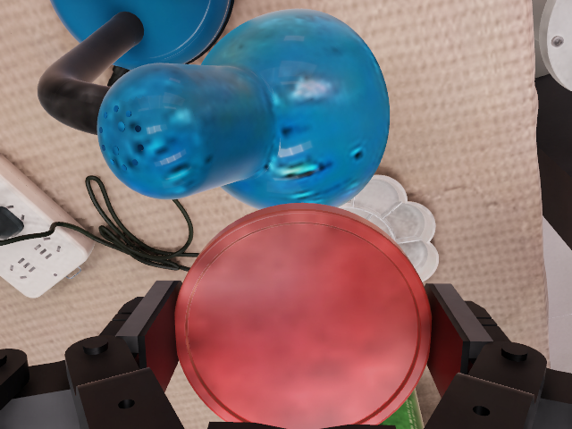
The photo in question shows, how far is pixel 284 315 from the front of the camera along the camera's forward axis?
0.141 meters

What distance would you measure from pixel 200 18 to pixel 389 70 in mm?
157

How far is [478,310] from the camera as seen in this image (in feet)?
0.447

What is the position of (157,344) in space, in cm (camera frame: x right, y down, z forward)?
(-3.1, 3.1, 12.5)

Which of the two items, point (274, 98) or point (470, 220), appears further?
point (470, 220)

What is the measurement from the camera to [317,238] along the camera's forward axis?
135 millimetres

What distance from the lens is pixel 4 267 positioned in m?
0.500

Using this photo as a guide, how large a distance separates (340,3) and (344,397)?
0.337 m

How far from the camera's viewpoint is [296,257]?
13.7cm

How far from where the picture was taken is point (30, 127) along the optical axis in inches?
18.14

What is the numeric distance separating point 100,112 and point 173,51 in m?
0.216

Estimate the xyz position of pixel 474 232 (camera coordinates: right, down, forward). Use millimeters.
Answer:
(181, 18, 498)

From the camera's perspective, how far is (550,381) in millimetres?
104

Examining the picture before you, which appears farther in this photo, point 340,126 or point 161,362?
point 340,126

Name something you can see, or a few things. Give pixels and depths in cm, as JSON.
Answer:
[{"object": "blue desk lamp", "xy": [304, 92], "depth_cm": 23.4}, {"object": "black lamp power cord", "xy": [117, 245], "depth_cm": 50.5}]

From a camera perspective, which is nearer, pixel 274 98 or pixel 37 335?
pixel 274 98

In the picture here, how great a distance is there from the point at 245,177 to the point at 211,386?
11.4 cm

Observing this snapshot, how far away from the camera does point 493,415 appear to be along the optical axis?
77mm
